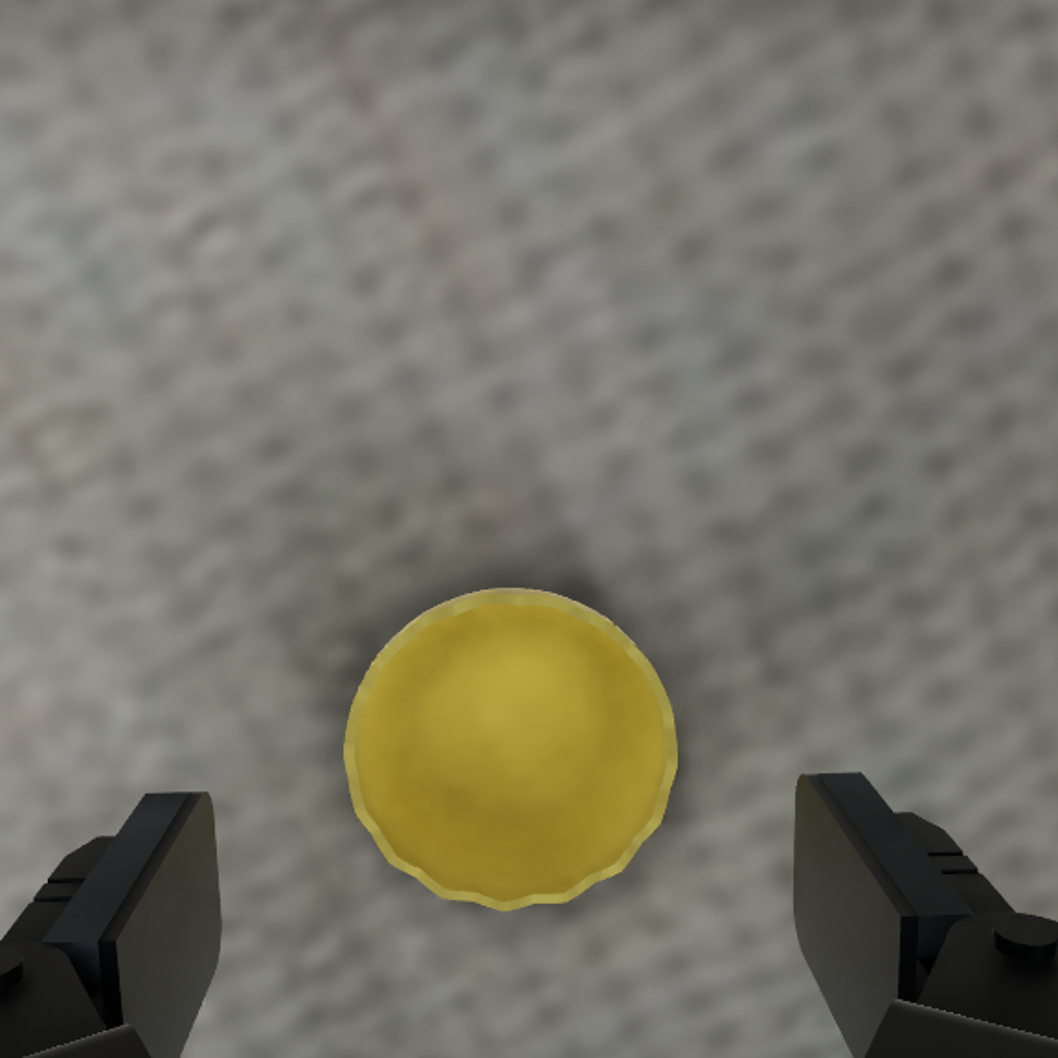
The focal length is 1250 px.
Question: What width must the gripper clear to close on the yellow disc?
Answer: About 1.9 inches.

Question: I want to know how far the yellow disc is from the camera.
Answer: About 7.6 inches.

